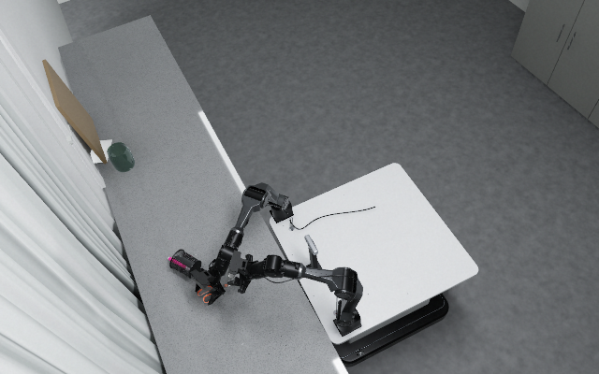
How far away from the viewer does the black mesh bin near (189,261) sit? Roughly is fine.
2.1 m

How far from the camera would you say the spot at pixel (376,268) is? Roughly is fine.
2.2 m

What depth would a depth sensor at the camera report for the spot at pixel (198,165)? Roughly is fine.
2.5 m

what depth is the spot at pixel (291,213) at
Roughly is fine.
2.4 m

Could you estimate how far the spot at pixel (141,285) is from the camera? Roughly is fine.
2.1 m

What's the length of the vector from the black mesh bin near (189,261) to the spot at pixel (377,186)? Roughly is fine.
1.0 m

